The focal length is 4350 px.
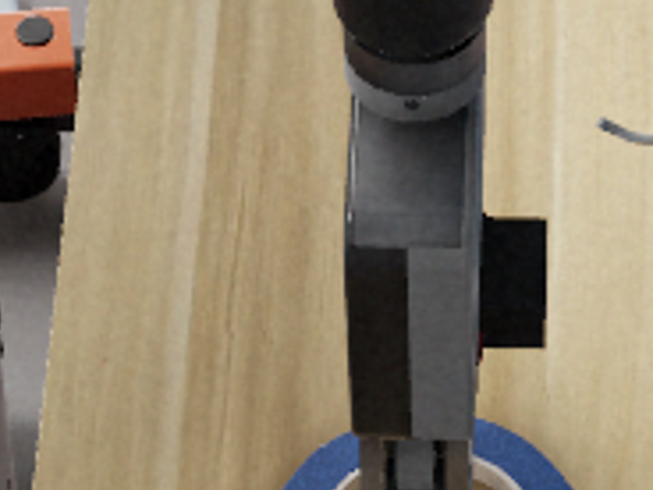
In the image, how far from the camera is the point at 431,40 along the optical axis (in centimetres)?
135.9

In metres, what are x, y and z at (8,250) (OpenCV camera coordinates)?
(-0.184, 0.003, 2.535)

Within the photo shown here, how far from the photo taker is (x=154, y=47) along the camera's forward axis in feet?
5.866

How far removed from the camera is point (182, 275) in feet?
5.624

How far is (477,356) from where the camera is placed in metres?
1.477

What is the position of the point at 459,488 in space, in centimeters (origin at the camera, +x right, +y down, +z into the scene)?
(4.5, 8.3, 147.7)

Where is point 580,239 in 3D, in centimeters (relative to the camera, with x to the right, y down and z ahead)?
(10.0, -0.2, 172.2)

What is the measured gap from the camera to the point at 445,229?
4.492 feet

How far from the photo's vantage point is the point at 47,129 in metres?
2.469

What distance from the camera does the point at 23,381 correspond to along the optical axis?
247.6cm

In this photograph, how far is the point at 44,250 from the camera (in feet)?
8.315

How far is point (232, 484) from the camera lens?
1.651 meters
